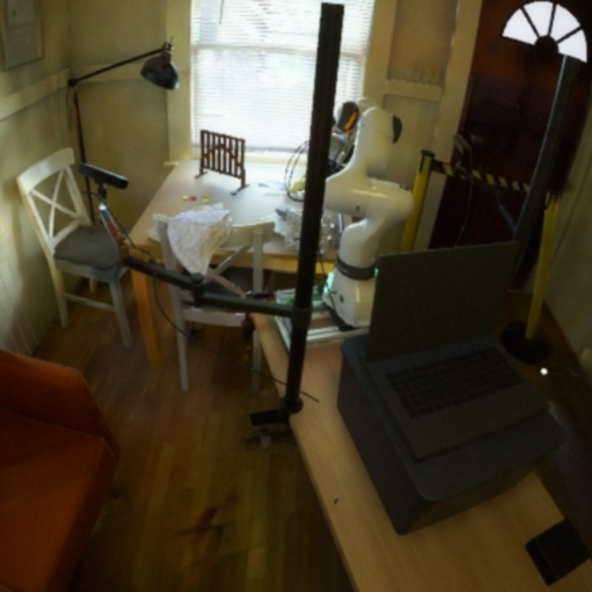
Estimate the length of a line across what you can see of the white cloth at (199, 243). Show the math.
True size ≈ 19.5 cm
Endpoints: (170, 246), (227, 241)
Size in pixels = √((227 - 170)² + (246 - 241)²) = 57 px
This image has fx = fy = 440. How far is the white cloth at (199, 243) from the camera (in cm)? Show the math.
Depth = focal length · true size / size in pixels = 440 · 19.5 / 57 = 150.5 cm
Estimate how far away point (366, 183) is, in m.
1.129
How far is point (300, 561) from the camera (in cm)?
136.4
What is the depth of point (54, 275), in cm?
200.7
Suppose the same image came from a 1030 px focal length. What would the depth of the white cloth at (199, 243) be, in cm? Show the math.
Depth = focal length · true size / size in pixels = 1030 · 19.5 / 57 = 352.4 cm
